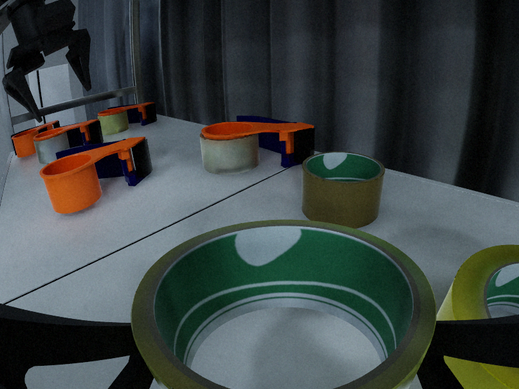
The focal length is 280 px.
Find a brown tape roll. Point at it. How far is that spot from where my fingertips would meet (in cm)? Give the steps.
Where the fingertips would meet: pixel (283, 351), depth ≈ 7.7 cm
Brown tape roll: pixel (348, 192), depth ≈ 24.2 cm
Ahead = object depth − fingertip depth = 24.2 − 7.7 = 16.5 cm
Right of the fingertips ≈ 5.2 cm
Down from the fingertips ≈ -3.4 cm
Distance = √(ahead² + right² + down²) = √(16.5² + 5.2² + (-3.4)²) = 17.6 cm
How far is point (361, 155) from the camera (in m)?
0.31
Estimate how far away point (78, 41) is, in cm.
27.6
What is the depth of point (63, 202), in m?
0.24
